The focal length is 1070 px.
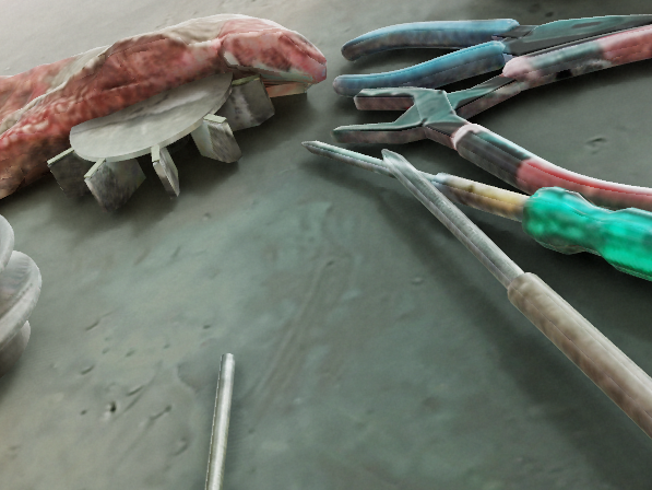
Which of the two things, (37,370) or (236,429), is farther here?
(37,370)

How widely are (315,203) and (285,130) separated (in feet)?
0.235

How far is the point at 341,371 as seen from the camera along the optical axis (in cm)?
37.8

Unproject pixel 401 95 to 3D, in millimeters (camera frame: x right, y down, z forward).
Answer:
(35, -68, 491)

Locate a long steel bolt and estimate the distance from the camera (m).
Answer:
(222, 435), 0.365 m

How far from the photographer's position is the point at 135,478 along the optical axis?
37.1cm

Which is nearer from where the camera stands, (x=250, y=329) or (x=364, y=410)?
(x=364, y=410)

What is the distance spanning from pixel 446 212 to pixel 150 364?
0.129 m

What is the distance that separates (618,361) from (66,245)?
292mm

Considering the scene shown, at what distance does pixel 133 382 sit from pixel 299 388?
0.074 metres

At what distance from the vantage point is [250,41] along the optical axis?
51.2cm

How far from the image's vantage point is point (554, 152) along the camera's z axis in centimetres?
43.5

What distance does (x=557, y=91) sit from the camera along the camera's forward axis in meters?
0.469

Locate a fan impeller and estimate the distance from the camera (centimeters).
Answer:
[94, 160], 51.6 centimeters

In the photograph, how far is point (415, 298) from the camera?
0.395 metres

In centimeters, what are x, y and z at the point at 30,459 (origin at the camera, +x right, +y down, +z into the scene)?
(-11.1, 8.0, 39.8)

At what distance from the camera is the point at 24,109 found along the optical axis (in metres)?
0.583

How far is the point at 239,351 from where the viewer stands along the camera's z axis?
405mm

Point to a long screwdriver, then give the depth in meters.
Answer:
(536,300), 0.343 meters

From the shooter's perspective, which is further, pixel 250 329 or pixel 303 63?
pixel 303 63
